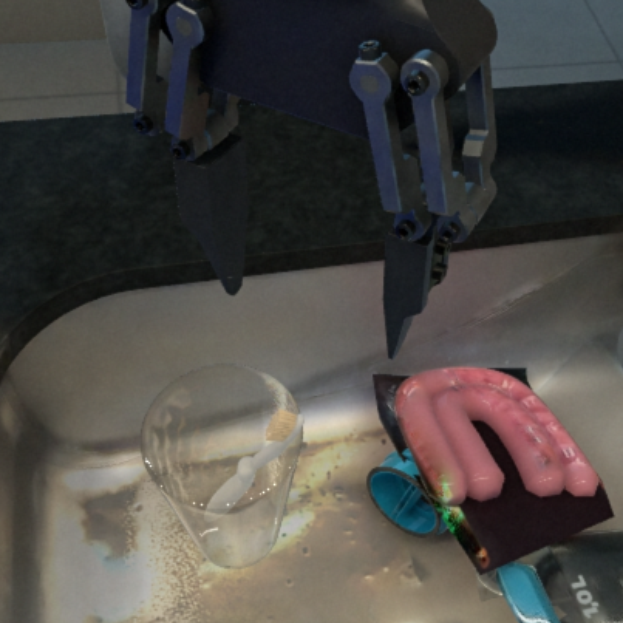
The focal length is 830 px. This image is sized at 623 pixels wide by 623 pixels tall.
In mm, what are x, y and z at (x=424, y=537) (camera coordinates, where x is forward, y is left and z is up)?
(536, -74, -146)

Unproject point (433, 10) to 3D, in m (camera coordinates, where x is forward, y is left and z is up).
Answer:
(0.183, -0.028, 0.068)

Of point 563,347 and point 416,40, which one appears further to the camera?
point 563,347

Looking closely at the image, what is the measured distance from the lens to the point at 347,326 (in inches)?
22.59

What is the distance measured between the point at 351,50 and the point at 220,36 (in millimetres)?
38

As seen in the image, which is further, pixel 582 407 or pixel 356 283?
pixel 582 407

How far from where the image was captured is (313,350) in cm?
58.5

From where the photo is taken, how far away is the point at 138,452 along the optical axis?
0.581 m

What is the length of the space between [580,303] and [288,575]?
284 mm

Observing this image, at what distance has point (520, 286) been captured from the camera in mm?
573

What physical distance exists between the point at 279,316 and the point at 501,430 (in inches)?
6.60

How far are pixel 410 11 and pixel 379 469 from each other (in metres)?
0.385

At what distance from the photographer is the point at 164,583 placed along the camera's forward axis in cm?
53.7

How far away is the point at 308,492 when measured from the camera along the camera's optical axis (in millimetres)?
571

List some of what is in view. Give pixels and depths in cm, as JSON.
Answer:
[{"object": "pink u-shaped pack", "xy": [498, 422], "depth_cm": 55.2}]

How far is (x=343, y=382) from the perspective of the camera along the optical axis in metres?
0.600

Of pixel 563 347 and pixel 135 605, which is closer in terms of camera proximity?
pixel 135 605

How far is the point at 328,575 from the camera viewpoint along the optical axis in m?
0.540
